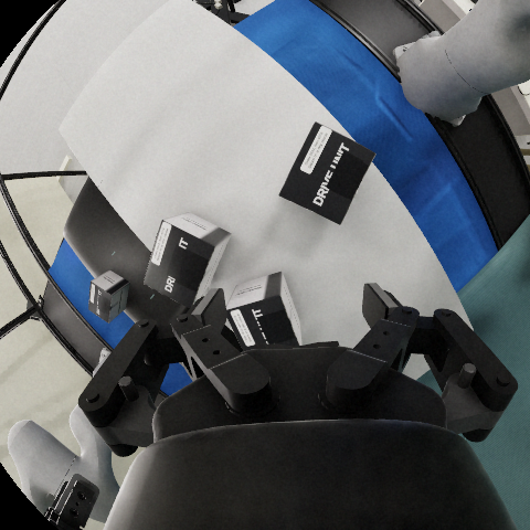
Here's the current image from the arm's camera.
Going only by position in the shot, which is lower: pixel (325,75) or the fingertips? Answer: the fingertips
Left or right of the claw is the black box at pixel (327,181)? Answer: right
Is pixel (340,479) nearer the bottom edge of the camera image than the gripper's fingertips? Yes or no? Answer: yes
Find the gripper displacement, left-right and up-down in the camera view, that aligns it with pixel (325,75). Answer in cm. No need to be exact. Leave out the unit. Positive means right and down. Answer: (+6, -28)
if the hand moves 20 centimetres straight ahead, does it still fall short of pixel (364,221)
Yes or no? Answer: no
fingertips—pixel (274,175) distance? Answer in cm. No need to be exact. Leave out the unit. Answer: 11
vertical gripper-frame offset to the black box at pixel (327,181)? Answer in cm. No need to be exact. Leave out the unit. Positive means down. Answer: -7
